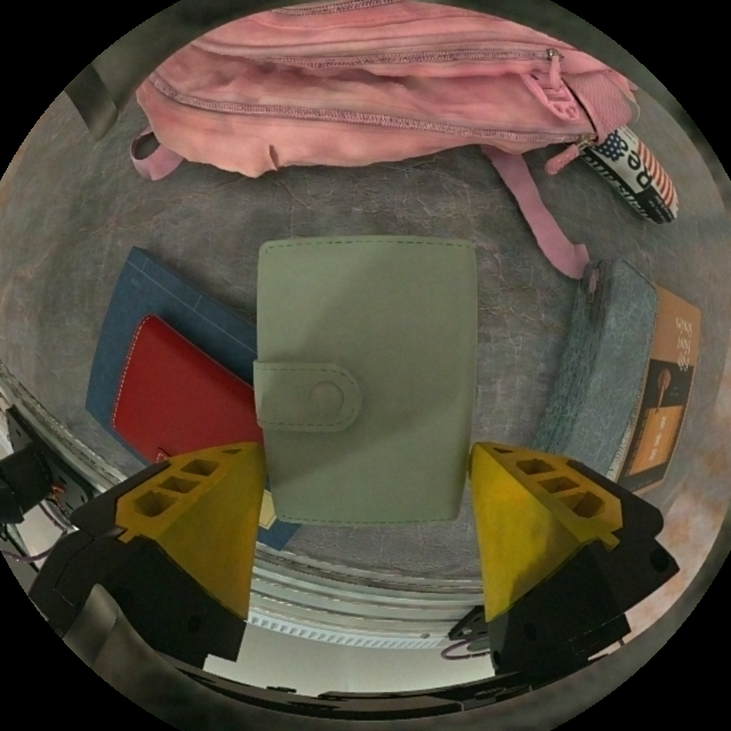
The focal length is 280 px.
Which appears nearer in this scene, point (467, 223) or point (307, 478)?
point (307, 478)

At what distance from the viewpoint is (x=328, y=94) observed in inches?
3.11

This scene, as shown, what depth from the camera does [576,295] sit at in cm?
15.0

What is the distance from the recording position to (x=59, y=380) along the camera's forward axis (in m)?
0.144

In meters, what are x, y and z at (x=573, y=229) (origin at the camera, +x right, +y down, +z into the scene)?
(0.146, -0.096, 0.143)

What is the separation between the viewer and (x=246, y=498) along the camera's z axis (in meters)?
0.077

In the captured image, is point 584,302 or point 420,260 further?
point 584,302

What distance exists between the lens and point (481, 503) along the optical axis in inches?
3.17

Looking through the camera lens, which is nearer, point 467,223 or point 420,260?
point 420,260

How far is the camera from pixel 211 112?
0.080 meters

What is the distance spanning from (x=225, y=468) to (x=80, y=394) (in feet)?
0.698

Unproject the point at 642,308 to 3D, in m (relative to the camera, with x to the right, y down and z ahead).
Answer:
(0.182, -0.037, 0.119)

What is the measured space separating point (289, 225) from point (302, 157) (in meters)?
0.042

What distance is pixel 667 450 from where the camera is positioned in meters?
0.170

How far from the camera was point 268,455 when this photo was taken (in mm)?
91

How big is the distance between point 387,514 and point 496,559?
0.043m

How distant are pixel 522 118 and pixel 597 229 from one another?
0.375 feet
